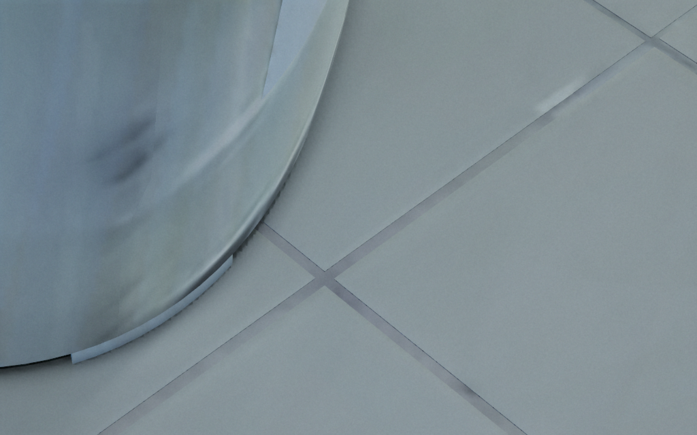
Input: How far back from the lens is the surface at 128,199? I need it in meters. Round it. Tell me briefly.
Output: 0.33 metres or so.
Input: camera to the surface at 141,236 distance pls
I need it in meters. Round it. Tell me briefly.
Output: Maybe 0.35 metres.
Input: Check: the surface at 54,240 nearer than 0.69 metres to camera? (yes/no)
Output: Yes
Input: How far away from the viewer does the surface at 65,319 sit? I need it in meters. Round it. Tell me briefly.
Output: 0.36 metres.
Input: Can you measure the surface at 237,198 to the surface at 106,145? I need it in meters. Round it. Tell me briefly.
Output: Roughly 0.05 metres in a straight line.
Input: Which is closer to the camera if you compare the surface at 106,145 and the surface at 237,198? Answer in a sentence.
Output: The surface at 106,145 is closer.
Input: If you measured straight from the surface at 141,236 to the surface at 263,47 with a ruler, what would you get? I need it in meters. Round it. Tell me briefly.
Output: About 0.04 metres.
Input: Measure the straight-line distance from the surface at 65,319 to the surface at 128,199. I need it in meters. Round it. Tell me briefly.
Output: 0.03 metres or so.
